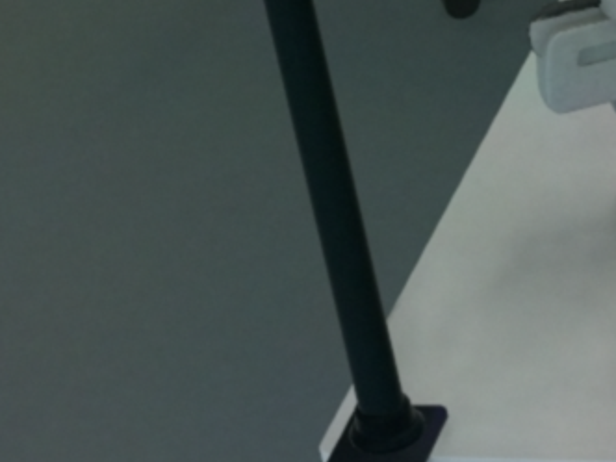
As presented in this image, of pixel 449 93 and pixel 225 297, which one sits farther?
pixel 449 93

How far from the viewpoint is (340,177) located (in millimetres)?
2187

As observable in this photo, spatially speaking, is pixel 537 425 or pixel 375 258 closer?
pixel 537 425

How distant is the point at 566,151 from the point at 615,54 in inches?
9.10

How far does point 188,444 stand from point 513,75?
92.4cm

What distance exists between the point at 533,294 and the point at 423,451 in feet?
0.743

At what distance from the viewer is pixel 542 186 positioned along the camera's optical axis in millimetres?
2598

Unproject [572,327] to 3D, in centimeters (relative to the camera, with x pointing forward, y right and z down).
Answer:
(240.1, 20.7, 7.6)

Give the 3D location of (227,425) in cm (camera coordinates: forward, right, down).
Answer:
(376.6, -9.9, 24.0)

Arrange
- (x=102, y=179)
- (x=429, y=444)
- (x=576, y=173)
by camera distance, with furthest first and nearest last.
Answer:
(x=102, y=179) → (x=576, y=173) → (x=429, y=444)

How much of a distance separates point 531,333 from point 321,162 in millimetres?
310

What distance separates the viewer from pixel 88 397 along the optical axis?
388.7cm

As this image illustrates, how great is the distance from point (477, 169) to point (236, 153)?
5.713 feet

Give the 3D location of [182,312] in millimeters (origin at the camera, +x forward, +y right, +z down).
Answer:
(4020, -164, 107)

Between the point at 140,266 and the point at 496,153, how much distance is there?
153.8 cm

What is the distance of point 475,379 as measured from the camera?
236.6cm

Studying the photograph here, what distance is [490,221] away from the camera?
8.417 ft

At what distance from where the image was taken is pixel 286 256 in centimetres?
408.9

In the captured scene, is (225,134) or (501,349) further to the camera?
(225,134)

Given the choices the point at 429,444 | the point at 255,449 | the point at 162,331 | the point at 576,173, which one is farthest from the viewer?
the point at 162,331

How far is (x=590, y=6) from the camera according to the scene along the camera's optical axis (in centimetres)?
241.0

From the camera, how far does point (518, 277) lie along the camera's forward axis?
2.481 metres

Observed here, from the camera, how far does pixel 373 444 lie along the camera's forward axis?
229.1cm
